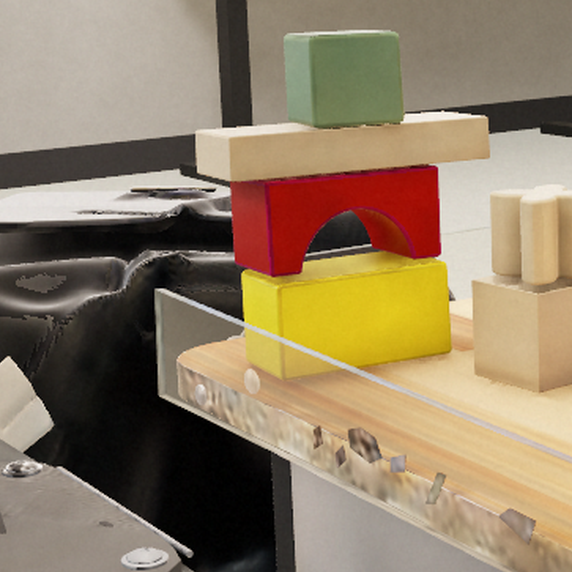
Find the depth of the wooden plus-shaped block at [539, 232]. Round it.
=> 48 centimetres
Find the depth of the point at [260, 252]. Round it.
=> 51 centimetres
Find the depth of the point at [319, 333]. Round it.
=> 51 centimetres
Find the depth of the green block at [364, 82]. Round it.
=> 50 centimetres
Find the depth of the point at [84, 352]. Round it.
=> 67 centimetres
Find the depth of the natural wood plank at [427, 144]. Round it.
=> 52 centimetres
How far is the point at [219, 498] from where the picture was taken? Round it.
=> 73 centimetres
